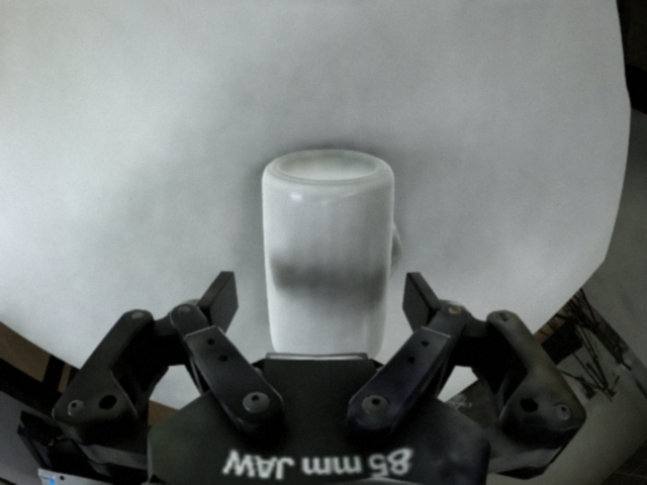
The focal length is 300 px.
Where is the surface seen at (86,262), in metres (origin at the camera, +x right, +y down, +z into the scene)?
(-0.173, 0.014, 0.168)

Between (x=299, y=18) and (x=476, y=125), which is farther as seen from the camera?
(x=476, y=125)

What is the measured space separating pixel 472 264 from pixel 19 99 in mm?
421

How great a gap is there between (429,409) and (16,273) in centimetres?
28.9

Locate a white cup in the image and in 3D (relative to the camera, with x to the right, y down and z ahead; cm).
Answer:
(344,300), at (1.1, 3.0, 15.0)

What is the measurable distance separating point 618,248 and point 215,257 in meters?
1.778

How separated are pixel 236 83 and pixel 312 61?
4.5cm

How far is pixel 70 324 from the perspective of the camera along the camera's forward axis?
190mm

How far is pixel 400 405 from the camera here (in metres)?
0.056

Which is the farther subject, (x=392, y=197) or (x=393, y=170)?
(x=393, y=170)

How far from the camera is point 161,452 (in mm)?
47

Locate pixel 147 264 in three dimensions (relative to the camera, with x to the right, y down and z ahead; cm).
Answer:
(-12.6, 1.6, 18.6)

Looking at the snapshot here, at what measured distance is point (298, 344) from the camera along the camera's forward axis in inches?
6.68

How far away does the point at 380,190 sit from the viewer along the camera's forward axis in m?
0.131

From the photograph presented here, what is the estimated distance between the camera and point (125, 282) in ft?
0.617

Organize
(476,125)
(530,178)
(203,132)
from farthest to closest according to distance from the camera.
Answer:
(530,178), (476,125), (203,132)

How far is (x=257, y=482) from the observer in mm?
43

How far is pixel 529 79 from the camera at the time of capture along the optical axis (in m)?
0.188
